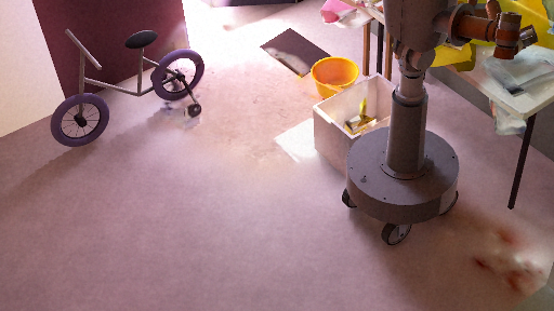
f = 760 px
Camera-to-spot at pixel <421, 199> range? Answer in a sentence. The z-distance from the camera to the spot at pixel <421, 199> is 11.5 ft.
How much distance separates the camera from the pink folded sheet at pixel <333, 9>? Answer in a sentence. The camera sees the pink folded sheet at pixel <333, 9> at a depth of 13.4 ft.
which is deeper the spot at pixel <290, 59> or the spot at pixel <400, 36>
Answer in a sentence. Between the spot at pixel <290, 59> and the spot at pixel <400, 36>, the more distant from the lens is the spot at pixel <290, 59>.
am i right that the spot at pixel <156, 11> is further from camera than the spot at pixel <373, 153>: Yes
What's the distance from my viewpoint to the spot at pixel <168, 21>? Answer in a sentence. The spot at pixel <168, 21> has a depth from the camera of 15.5 ft.
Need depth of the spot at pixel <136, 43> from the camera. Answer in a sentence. The z-distance from the camera to the spot at pixel <136, 43> is 13.7 ft.
